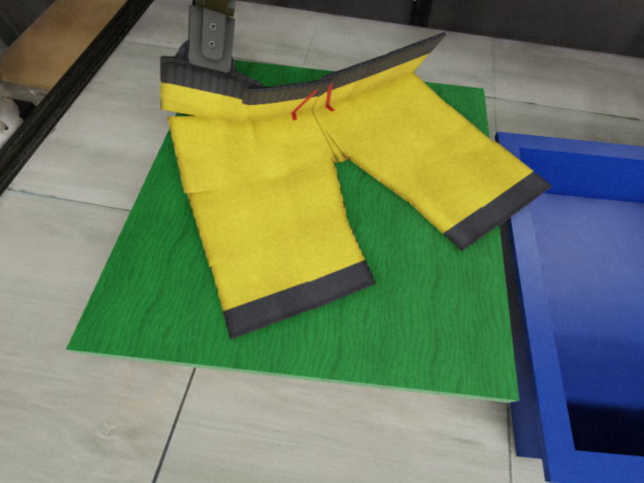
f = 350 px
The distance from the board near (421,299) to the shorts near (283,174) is 187 millimetres.
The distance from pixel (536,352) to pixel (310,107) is 332 millimetres.
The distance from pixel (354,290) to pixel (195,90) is 231 millimetres.
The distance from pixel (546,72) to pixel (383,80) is 347 millimetres.
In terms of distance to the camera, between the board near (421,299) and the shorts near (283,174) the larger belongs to the shorts.
